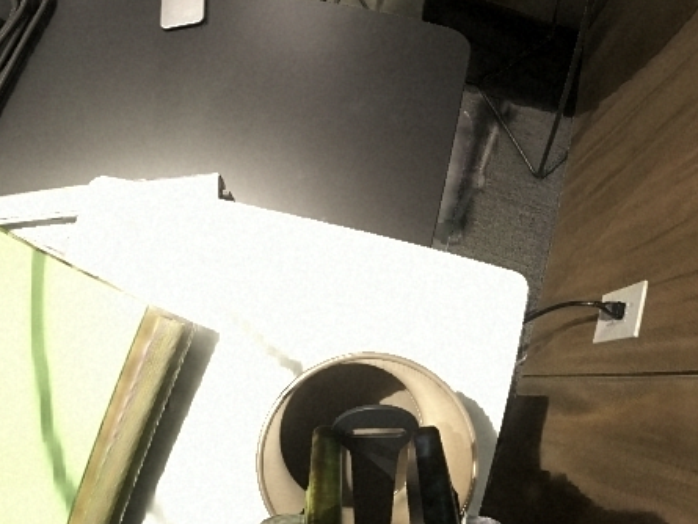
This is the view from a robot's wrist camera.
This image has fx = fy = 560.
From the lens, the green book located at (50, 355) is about 17.6 cm away.
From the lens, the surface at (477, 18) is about 137.3 cm away.
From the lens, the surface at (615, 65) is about 106.8 cm away.
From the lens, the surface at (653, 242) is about 72.7 cm away.
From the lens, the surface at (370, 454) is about 13.7 cm away.
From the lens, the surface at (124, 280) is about 22.3 cm away.
